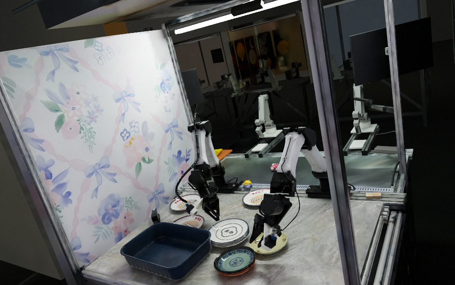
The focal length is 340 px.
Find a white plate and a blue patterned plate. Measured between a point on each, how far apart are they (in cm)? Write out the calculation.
White plate: pixel (232, 230), depth ≈ 146.6 cm
Blue patterned plate: pixel (233, 261), depth ≈ 126.1 cm
Gap in the image plane ≈ 6.4 cm
Depth gap = 146.6 - 126.1 = 20.5 cm
Straight-line distance = √(gap in the image plane² + depth gap²) = √(6.4² + 20.5²) = 21.5 cm
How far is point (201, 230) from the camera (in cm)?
141.6
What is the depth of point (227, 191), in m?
1.89
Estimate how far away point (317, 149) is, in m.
1.44
